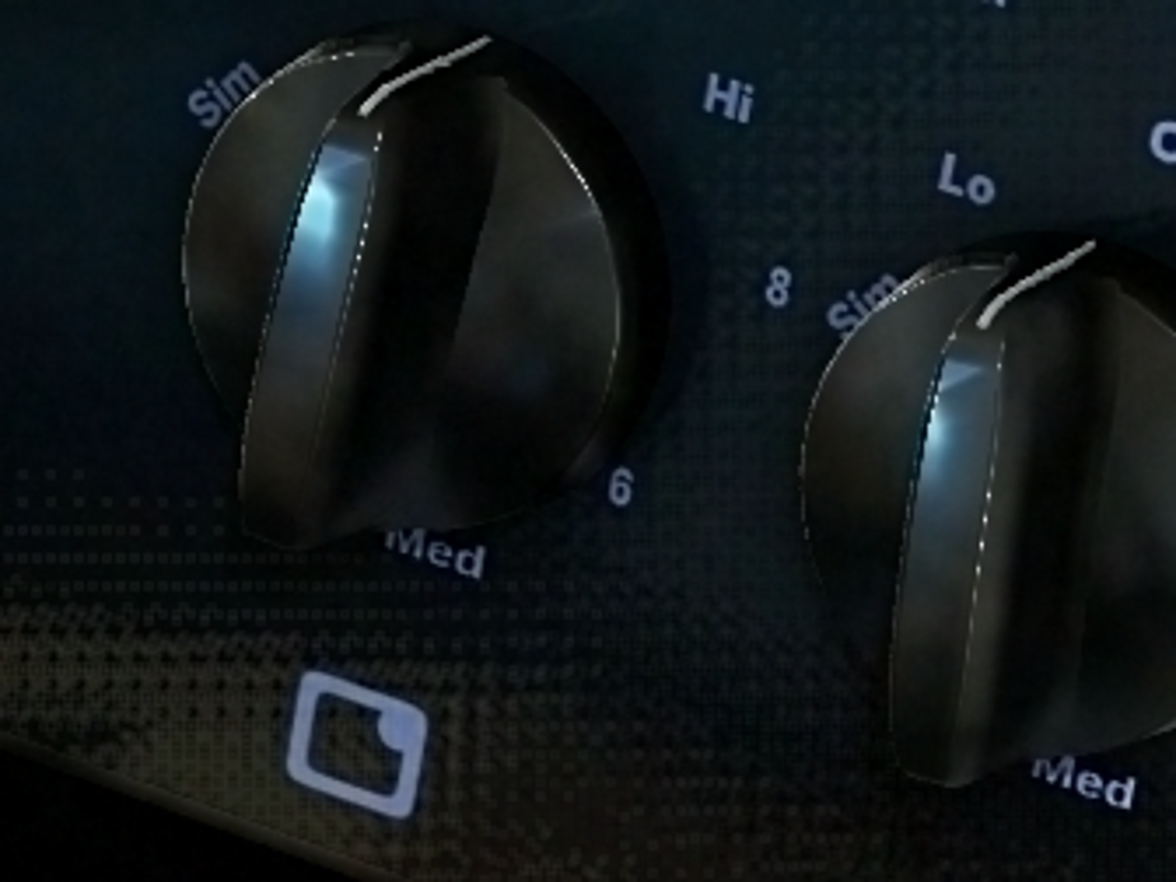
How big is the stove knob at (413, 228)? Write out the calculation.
Actual span ≈ 5.1 cm
Opposite edges: (361, 28), (491, 520)
Apparent span = √((491 - 361)² + (520 - 28)²) = 509 px
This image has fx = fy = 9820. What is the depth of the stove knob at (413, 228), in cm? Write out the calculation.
Depth = focal length × actual span / apparent span = 9820 × 5.1 / 509 = 98.4 cm
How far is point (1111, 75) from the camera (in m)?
0.949
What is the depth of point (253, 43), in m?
0.992
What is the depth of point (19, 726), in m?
1.026
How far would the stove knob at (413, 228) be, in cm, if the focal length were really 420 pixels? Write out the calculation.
Depth = focal length × actual span / apparent span = 420 × 5.1 / 509 = 4.2 cm
